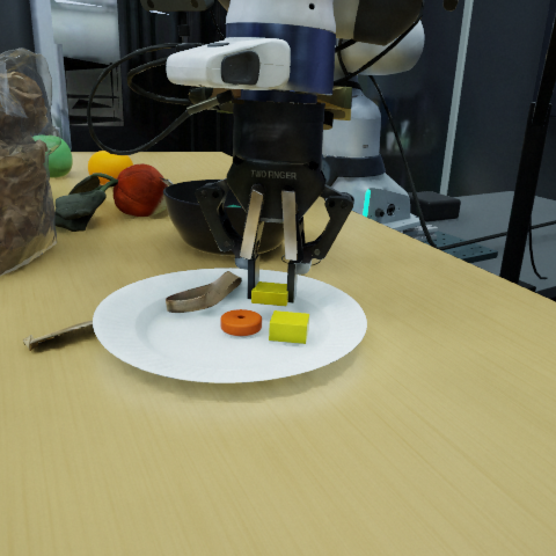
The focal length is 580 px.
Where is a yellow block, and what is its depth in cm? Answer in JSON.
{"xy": [269, 292], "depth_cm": 51.0}
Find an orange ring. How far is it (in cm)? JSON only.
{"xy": [228, 322], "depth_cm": 48.7}
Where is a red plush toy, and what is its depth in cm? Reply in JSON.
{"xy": [148, 183], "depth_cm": 82.2}
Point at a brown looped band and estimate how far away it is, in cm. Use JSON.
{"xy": [204, 293], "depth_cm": 54.5}
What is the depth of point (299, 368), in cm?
41.5
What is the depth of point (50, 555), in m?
0.266
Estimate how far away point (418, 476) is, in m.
0.337
